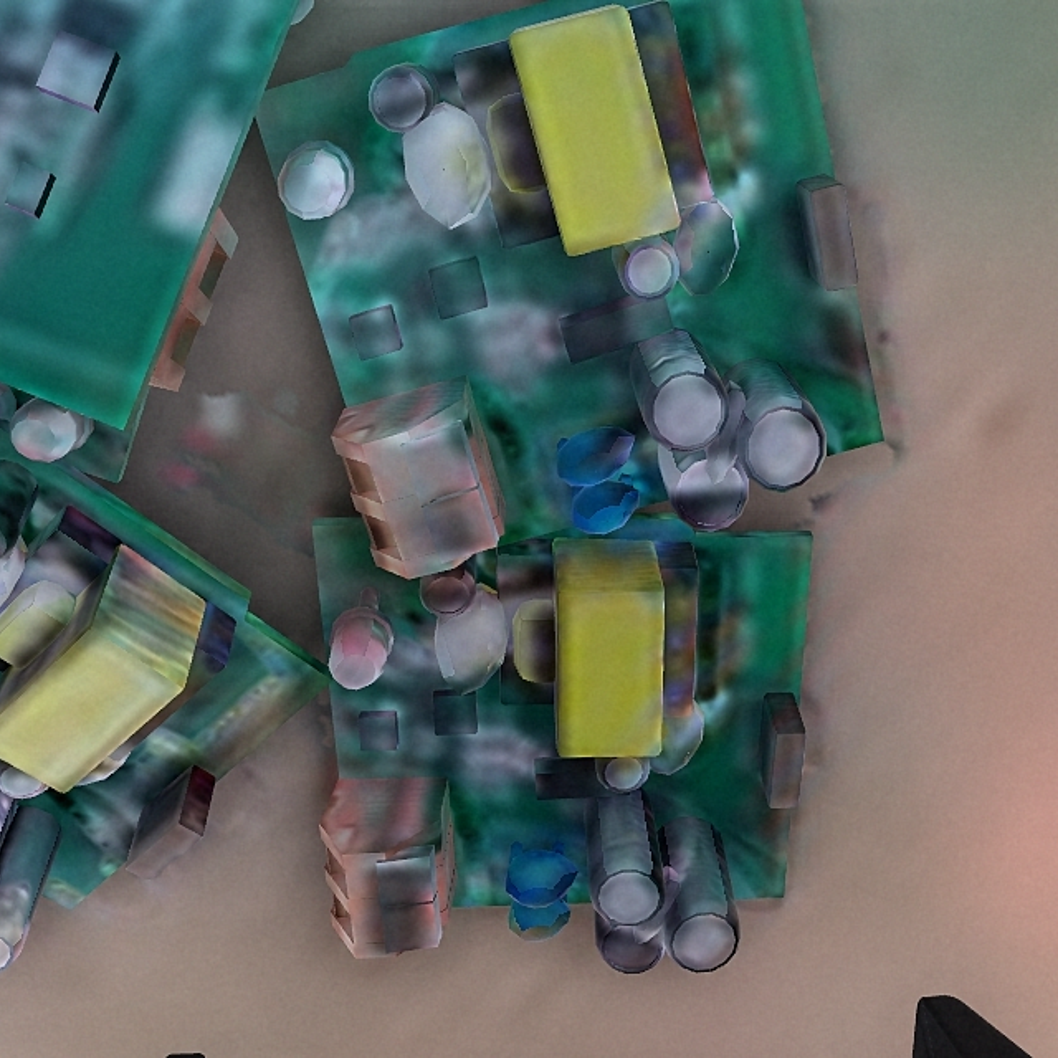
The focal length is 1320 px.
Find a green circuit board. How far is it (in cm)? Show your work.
Position in the image: (503, 776)
Opposite edges: (335, 743), (806, 743)
Size in pixels = 806 - 335 = 471 px
True size ≈ 4.8 cm
Distance = focal length × true size / size in pixels = 1320 × 4.8 / 471 = 13.5 cm
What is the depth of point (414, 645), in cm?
13.2
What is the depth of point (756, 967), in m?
0.154
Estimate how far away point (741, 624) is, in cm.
13.3
